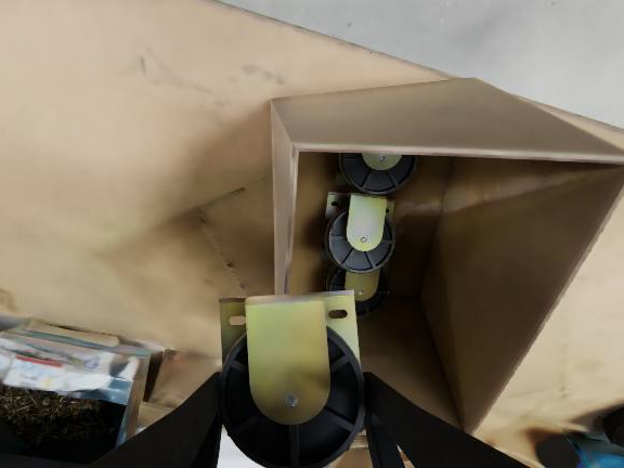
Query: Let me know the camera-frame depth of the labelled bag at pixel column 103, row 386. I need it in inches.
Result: 12.1 in.
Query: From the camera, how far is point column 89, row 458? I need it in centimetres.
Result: Point column 89, row 458 sits about 42.3 cm away.
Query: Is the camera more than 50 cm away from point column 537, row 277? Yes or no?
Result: No.
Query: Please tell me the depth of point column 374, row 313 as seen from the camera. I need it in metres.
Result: About 0.330 m.
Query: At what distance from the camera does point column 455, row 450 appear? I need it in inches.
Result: Roughly 3.3 in.
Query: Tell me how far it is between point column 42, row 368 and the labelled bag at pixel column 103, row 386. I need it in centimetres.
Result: 5.0 cm
